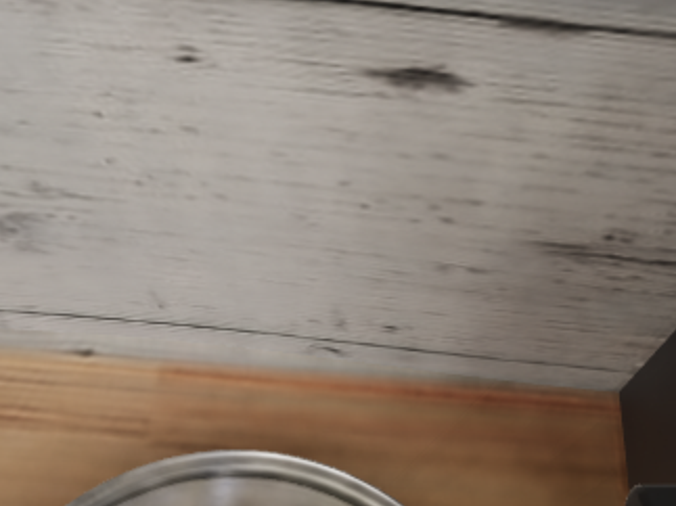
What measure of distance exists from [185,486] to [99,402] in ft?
0.137

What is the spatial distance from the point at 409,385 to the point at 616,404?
4.5cm

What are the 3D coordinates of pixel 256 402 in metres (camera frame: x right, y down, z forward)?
(-0.018, 0.032, 0.210)

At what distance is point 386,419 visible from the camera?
0.691 ft

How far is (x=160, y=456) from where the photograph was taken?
0.669 ft

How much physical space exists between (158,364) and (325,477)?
5.5 centimetres

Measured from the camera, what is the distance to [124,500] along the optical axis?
0.172 meters

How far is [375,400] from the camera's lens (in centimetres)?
21.2

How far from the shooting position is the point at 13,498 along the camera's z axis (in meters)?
0.198

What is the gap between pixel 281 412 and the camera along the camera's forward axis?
0.210 meters

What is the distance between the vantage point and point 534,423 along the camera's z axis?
0.696 ft

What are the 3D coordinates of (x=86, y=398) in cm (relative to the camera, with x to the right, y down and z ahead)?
(-5.4, 3.1, 20.8)

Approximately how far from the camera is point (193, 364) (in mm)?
213

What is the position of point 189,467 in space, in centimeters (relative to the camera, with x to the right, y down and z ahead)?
(-2.6, 3.8, 17.4)

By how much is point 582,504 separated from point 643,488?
16.3cm

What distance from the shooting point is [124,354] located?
0.213 metres
